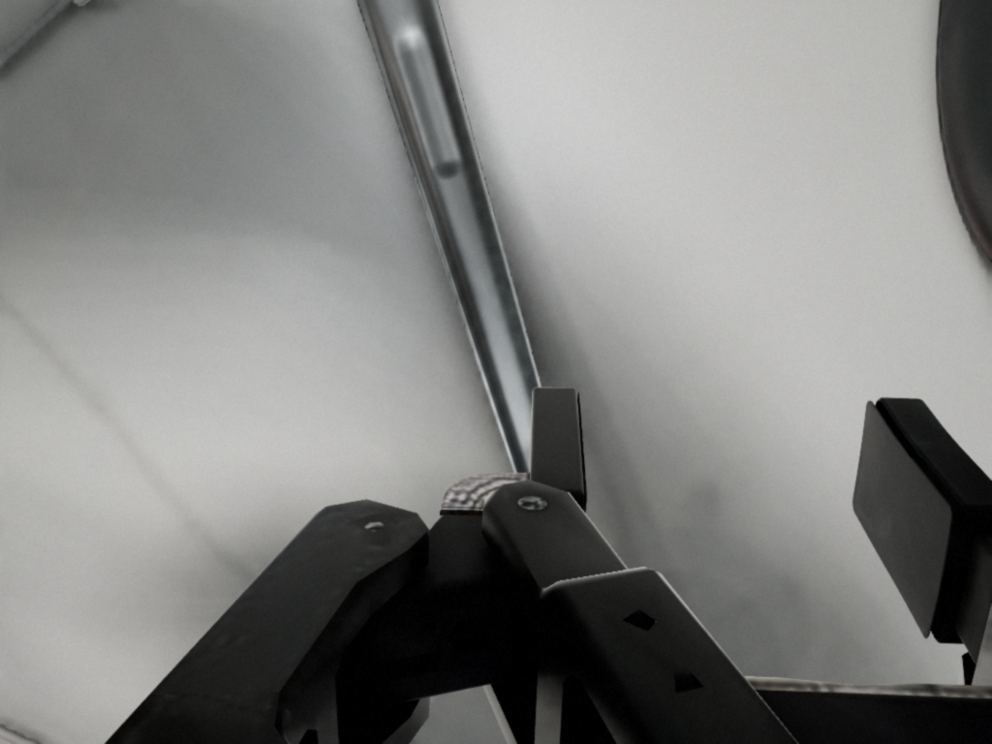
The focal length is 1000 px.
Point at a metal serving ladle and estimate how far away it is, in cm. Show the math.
Pixel: (484, 274)
Opposite edges: (435, 238), (495, 219)
Apparent span = sqrt((495 - 435)**2 + (238 - 219)**2) = 63 px
Real span ~ 1.8 cm
Depth = focal length * real span / apparent span = 1000 * 1.8 / 63 = 28.6 cm
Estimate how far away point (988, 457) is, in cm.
29.9
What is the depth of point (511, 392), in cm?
26.5
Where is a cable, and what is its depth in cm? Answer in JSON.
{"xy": [20, 42], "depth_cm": 27.2}
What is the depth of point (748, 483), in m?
0.29
